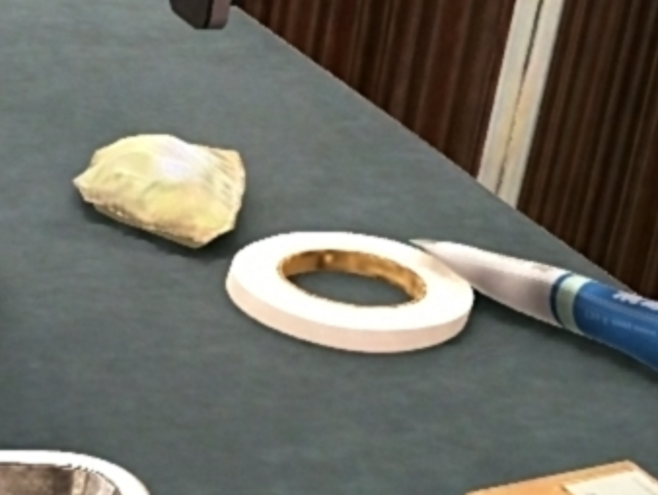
the white tape roll at (345, 328) further than 0.68 m from cam
A: Yes
B: No
A
Am I right that the beige crumpled packet at (197, 201) is closer to the camera than the surface at (618, 240), or not?
A: Yes
B: No
A
Estimate depth: the surface at (92, 106).
A: 1.304 m
B: 0.617 m
C: 2.757 m
D: 0.292 m
A
